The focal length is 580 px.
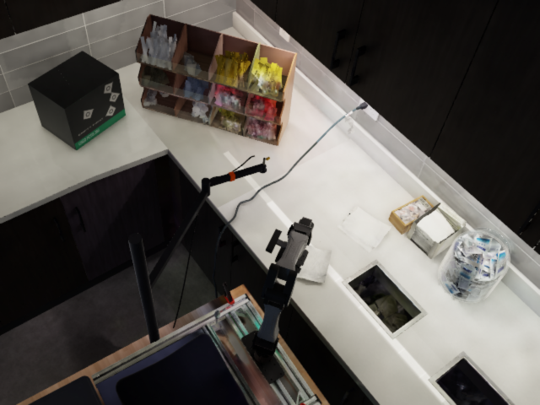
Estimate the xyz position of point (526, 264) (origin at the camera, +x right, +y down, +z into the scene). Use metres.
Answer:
(0.968, 0.234, 2.178)

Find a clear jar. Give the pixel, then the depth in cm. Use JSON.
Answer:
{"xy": [467, 272], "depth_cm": 209.8}

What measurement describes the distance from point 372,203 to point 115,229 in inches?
49.71

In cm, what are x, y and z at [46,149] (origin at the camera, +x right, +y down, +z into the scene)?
(-98.6, -23.3, 255.3)

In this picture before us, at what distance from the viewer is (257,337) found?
198.9cm

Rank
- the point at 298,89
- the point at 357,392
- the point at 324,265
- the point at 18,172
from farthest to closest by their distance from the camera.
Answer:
the point at 298,89 > the point at 18,172 > the point at 324,265 > the point at 357,392

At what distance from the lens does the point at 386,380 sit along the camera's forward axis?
2.025 metres

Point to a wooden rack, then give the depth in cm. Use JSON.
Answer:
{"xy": [205, 78], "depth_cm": 249.3}

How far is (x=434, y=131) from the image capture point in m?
1.784

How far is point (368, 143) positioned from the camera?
8.652 feet

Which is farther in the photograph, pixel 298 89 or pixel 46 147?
pixel 298 89

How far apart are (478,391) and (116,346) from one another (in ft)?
5.656

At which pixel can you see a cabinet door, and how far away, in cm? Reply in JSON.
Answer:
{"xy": [392, 45], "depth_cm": 176.9}

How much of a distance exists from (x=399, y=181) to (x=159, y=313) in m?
1.427

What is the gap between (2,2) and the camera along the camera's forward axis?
6.458ft

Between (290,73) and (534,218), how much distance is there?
120.8cm

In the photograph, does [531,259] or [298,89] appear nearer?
[531,259]

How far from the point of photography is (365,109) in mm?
2551

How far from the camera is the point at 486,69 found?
1.524 meters

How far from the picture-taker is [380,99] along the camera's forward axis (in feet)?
6.337

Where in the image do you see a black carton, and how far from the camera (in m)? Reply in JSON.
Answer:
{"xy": [104, 95], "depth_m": 2.518}
